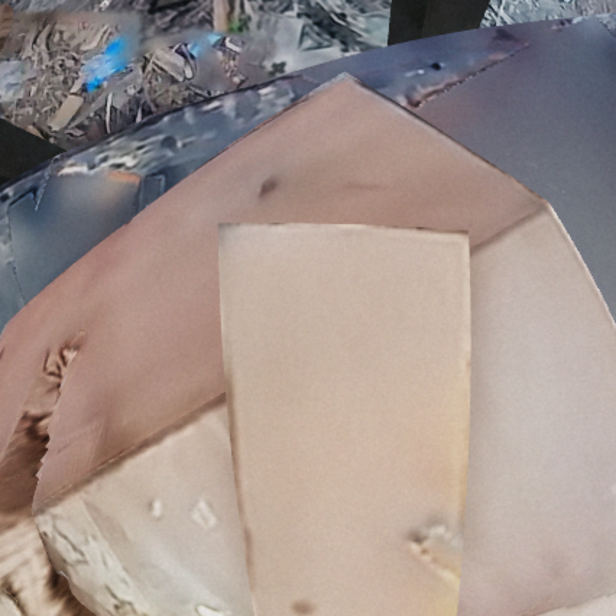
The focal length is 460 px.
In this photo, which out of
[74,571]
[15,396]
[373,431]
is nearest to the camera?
[373,431]

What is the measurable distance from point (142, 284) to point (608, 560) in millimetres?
236

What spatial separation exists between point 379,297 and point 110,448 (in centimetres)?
10.5

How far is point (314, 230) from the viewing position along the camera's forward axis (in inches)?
4.71

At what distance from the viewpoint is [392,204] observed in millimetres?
161

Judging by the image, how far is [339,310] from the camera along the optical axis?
11.9 cm

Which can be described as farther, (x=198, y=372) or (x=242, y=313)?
(x=198, y=372)

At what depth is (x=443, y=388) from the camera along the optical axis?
11.6 cm

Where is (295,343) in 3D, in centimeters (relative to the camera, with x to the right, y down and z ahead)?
(-0.3, 0.9, 12.1)

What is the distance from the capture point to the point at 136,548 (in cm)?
14.1

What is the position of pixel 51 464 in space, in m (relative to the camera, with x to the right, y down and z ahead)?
(-0.105, 0.061, 0.158)

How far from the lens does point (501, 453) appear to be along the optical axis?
0.127 meters

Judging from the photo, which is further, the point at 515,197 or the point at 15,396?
the point at 15,396

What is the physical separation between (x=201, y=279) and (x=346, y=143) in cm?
9.4

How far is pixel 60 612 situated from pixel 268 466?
0.160 m

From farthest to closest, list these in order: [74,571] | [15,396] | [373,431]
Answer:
[15,396] → [74,571] → [373,431]

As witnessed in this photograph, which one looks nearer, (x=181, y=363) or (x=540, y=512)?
(x=540, y=512)

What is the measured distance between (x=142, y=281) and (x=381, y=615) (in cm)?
18.3

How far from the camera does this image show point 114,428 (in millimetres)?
151

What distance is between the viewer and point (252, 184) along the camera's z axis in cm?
23.3

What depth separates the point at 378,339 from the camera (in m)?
0.118

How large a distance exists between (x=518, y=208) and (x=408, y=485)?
0.089 m

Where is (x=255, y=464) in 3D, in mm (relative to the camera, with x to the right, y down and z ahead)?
(-15, 44, 123)
